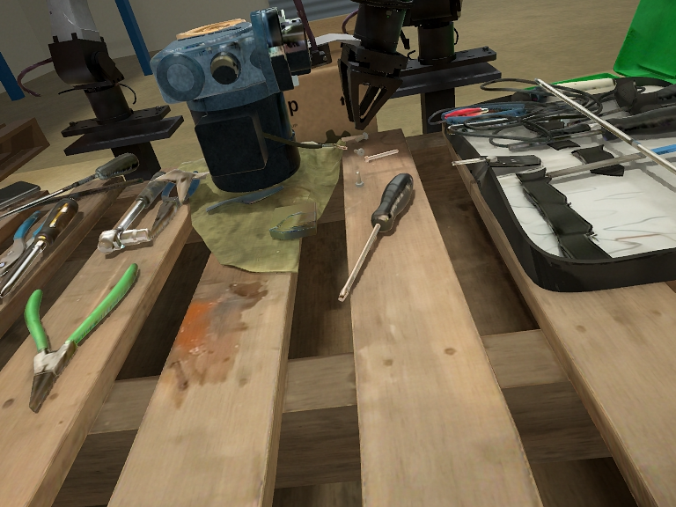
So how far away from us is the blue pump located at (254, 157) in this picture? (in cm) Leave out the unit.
51.9
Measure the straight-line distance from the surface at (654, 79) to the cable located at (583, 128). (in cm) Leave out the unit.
20.9
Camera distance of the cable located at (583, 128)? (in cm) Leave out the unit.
53.1
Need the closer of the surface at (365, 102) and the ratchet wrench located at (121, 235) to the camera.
ratchet wrench located at (121, 235)
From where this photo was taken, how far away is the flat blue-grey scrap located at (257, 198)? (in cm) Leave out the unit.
55.4
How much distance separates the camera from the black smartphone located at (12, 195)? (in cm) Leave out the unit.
71.9
